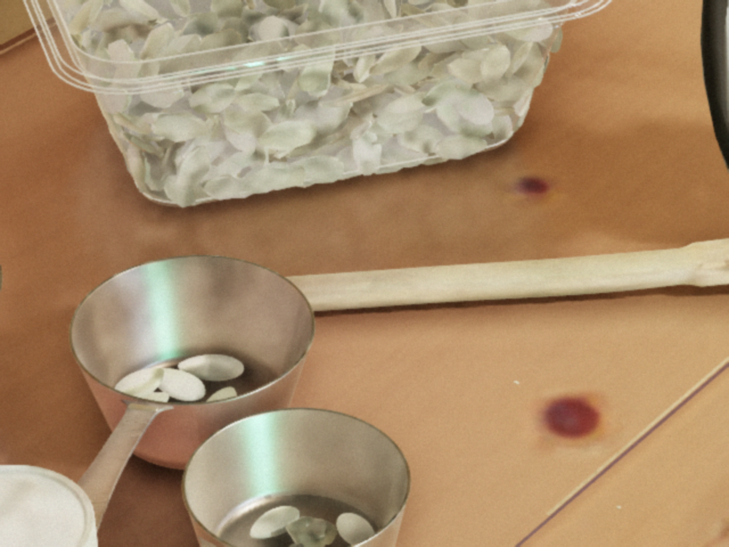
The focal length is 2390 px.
What's the range from the camera to the seed near [180, 389]?
[A] 231.6 centimetres
[B] 70.9 centimetres
[C] 156.1 centimetres
[D] 105.2 centimetres
B
What's the depth to the wooden spoon near [661, 271]?
[A] 8.0 centimetres
[B] 74.6 centimetres
[C] 16.9 centimetres
[D] 35.4 centimetres
B
Can you tell if the spot at pixel [579, 301] is more than 100 centimetres away from the camera?
[A] No
[B] Yes
A
how far is it the seed near [180, 389] to the wooden spoon near [661, 271]
[A] 9.2 centimetres
[B] 5.5 centimetres
[C] 15.5 centimetres
C
What distance is there between the spot at pixel [695, 42] and the spot at pixel [608, 513]?
[A] 26.3 centimetres
[B] 17.9 centimetres
A
What's the z-distance of the spot at pixel [179, 300] from the camera?
[A] 18.5 centimetres
[B] 36.5 centimetres
[C] 72.0 centimetres
C
Depth estimate for the spot at pixel [532, 153], please.
[A] 24.3 centimetres
[B] 44.7 centimetres
[C] 82.2 centimetres
[D] 151.2 centimetres
C
